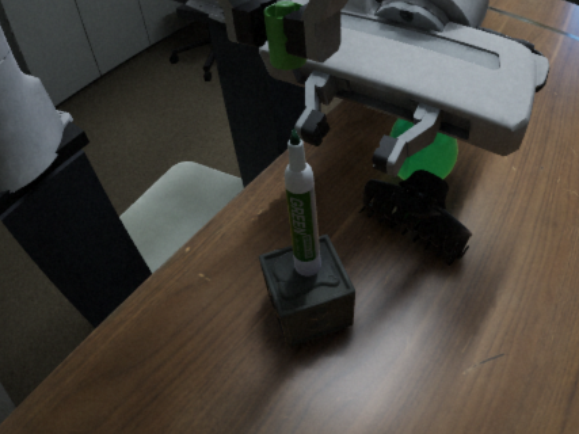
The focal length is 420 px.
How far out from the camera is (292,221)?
25.0 centimetres

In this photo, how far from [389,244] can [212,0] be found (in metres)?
0.589

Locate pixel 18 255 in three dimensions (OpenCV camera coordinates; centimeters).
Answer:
(-111.8, 17.5, 150.4)

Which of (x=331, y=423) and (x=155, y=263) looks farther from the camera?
(x=155, y=263)

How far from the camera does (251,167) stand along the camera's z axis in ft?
3.243

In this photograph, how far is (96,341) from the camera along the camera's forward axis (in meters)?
0.325

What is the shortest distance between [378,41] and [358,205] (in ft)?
0.559

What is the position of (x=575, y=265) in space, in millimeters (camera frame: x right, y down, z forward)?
(260, 48, 325)

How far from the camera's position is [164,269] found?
369 mm

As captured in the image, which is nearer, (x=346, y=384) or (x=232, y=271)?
(x=346, y=384)

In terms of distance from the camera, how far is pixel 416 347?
30.1 centimetres

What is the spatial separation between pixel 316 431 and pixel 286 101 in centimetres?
66.8

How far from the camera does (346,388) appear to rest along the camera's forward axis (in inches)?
11.30

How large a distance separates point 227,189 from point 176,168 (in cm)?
18.9

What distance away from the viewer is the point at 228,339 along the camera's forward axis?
1.052 ft

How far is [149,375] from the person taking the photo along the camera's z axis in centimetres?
30.4

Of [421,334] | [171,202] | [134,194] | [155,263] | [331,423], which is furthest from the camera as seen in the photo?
[134,194]
